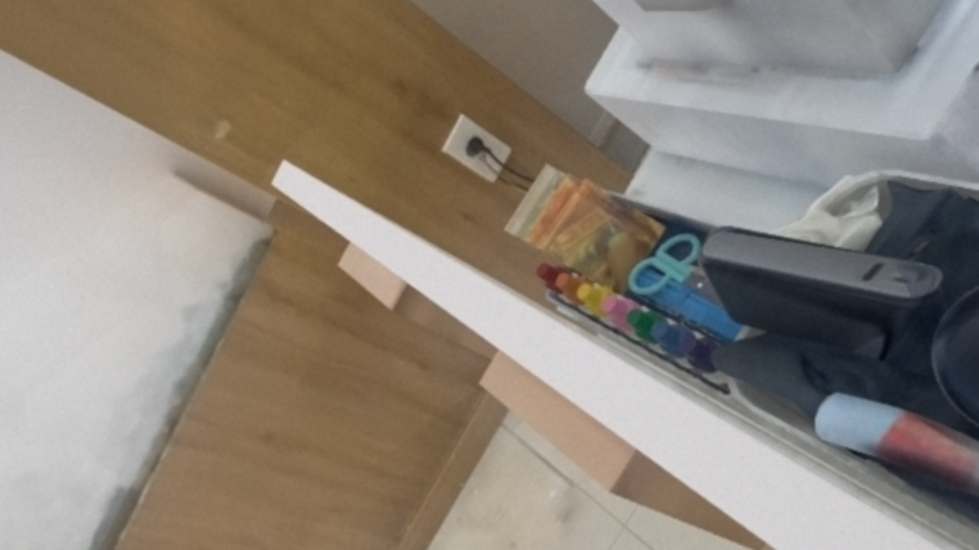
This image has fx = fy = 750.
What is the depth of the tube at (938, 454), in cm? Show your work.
Real span ≈ 1.9 cm
Edges: (930, 477), (949, 427)
Apparent span = sqrt((949 - 930)^2 + (477 - 427)^2) = 53 px
Distance = focal length * real span / apparent span = 750 * 1.9 / 53 = 26.9 cm
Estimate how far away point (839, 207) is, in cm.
35.7
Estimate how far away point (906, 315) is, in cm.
28.1
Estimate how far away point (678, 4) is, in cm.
36.1
